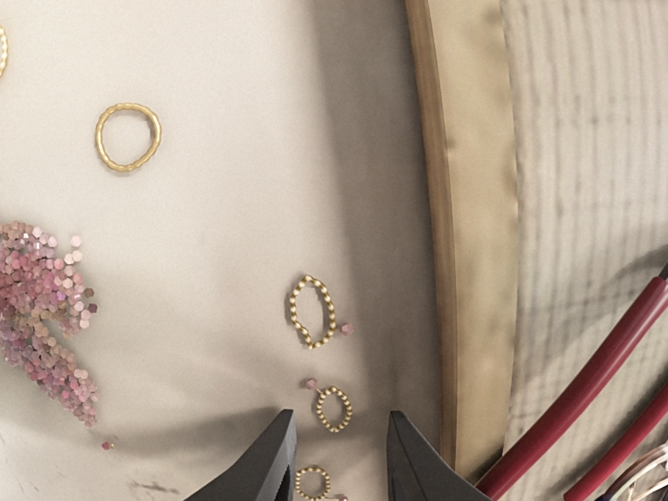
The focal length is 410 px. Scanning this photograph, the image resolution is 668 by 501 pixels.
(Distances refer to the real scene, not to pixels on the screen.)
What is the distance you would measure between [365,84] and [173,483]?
0.458ft

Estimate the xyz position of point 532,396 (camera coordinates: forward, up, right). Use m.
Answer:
(0.096, -0.039, 0.053)

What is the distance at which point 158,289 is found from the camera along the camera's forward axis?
0.096m

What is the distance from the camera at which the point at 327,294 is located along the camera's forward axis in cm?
9.3

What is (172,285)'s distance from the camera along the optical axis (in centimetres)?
9.6

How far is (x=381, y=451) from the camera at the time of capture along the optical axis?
112 mm

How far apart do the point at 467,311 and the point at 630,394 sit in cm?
7.7

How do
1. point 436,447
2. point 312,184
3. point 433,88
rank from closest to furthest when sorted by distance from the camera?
point 433,88, point 312,184, point 436,447

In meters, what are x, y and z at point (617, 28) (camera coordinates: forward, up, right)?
(0.065, 0.049, 0.061)

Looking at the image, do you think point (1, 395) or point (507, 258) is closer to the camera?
point (507, 258)

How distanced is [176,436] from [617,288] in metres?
0.133

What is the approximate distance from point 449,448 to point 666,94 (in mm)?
102

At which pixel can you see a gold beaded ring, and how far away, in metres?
[138,162], 0.083 metres

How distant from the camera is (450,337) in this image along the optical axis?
8.1 centimetres

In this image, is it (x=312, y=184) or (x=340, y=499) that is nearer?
(x=312, y=184)

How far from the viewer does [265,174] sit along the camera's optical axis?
8.6cm

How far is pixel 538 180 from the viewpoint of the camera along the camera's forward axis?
0.078 meters

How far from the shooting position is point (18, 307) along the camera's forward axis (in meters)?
0.097
